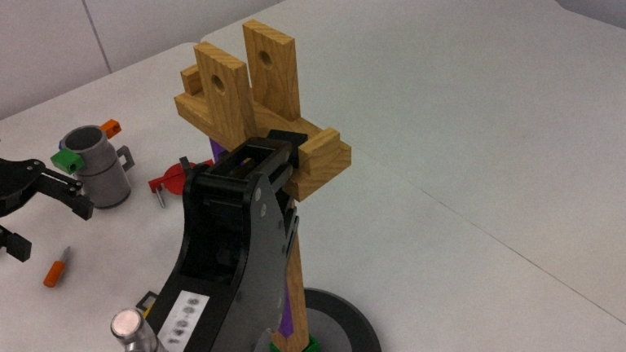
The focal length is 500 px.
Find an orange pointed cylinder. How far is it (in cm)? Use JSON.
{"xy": [51, 276], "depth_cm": 56.6}
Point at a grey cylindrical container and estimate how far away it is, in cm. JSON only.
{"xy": [86, 142], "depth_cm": 63.5}
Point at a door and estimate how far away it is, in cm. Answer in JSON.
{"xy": [173, 182], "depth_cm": 66.0}
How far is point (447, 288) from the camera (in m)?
0.546
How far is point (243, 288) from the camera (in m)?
0.171
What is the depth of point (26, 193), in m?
0.473
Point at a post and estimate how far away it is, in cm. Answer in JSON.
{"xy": [244, 113], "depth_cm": 22.7}
